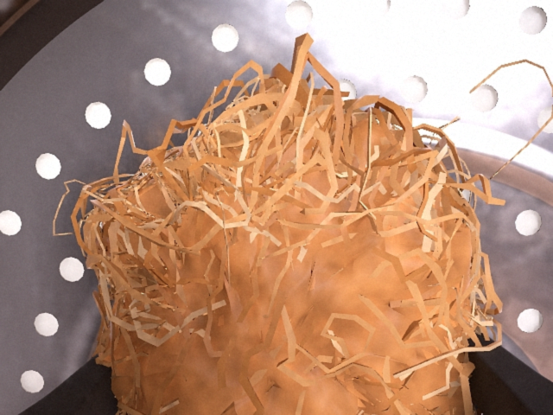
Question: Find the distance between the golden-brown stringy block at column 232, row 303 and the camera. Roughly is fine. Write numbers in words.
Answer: Eight centimetres

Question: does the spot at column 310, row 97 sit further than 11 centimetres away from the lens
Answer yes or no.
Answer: No

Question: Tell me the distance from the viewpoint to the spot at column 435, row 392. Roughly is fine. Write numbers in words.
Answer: Nine centimetres

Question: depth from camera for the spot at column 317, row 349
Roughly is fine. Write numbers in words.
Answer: Nine centimetres

